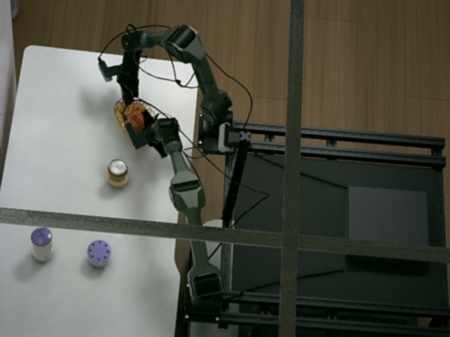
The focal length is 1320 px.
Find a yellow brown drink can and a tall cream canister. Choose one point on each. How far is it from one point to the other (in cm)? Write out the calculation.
Yellow brown drink can: pixel (114, 180), depth ≈ 423.9 cm
Tall cream canister: pixel (39, 255), depth ≈ 410.6 cm
Gap in the image plane ≈ 32.2 cm
Depth gap = 423.9 − 410.6 = 13.3 cm
Straight-line distance = √(gap in the image plane² + depth gap²) = √(32.2² + 13.3²) = 34.8 cm
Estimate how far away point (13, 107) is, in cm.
473.4
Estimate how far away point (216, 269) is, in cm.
393.0
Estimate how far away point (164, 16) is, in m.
5.53
